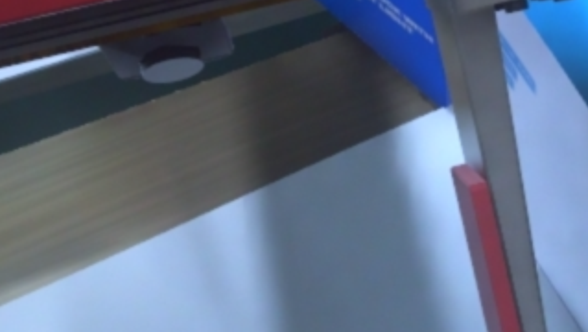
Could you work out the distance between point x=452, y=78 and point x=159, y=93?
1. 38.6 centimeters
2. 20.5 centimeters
1. 38.6 centimeters
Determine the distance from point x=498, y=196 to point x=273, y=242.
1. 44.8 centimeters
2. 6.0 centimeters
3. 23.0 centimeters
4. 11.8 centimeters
3. 23.0 centimeters
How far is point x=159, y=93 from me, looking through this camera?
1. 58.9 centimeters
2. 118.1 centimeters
1. 58.9 centimeters
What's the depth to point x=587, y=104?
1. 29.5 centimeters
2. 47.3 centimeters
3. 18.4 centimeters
1. 29.5 centimeters
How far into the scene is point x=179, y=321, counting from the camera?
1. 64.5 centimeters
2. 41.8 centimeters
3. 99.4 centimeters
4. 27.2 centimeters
2. 41.8 centimeters
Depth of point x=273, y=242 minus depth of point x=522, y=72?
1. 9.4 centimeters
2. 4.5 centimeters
1. 9.4 centimeters
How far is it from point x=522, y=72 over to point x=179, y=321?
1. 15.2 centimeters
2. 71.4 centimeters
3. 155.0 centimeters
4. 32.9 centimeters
1. 15.2 centimeters
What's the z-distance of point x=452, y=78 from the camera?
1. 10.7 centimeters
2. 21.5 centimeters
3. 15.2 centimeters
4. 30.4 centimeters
2. 21.5 centimeters
